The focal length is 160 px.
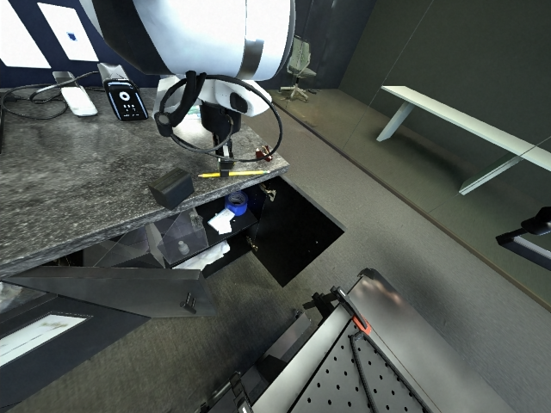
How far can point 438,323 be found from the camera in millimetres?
1197

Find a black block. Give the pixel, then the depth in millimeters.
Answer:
(175, 184), 326 millimeters

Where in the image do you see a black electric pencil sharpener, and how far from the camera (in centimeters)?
[111,74], 45.1 centimeters

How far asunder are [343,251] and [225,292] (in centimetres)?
97.6

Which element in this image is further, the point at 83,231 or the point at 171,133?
the point at 83,231

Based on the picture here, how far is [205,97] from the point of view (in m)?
0.26

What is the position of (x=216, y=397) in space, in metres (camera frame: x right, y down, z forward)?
(-0.272, 0.880, 0.755)

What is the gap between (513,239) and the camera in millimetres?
257

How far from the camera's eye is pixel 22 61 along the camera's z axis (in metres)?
0.46

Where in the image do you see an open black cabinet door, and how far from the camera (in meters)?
(286, 248), 0.756 meters

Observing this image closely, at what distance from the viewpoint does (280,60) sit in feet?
0.59

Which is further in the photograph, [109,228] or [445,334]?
[445,334]

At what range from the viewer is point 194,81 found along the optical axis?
17.1 cm

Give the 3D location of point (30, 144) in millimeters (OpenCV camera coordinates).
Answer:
(-562, -143, 376)

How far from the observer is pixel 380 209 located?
1851 millimetres

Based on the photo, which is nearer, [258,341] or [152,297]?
[152,297]

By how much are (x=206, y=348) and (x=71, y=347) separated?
20.31 inches

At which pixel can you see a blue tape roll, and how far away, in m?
(236, 196), 0.844 m

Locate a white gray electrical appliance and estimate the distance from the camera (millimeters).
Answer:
(83, 102), 447 millimeters

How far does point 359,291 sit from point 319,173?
175.8 cm

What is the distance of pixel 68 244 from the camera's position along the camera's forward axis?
0.920 ft

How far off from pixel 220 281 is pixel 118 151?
88.9cm
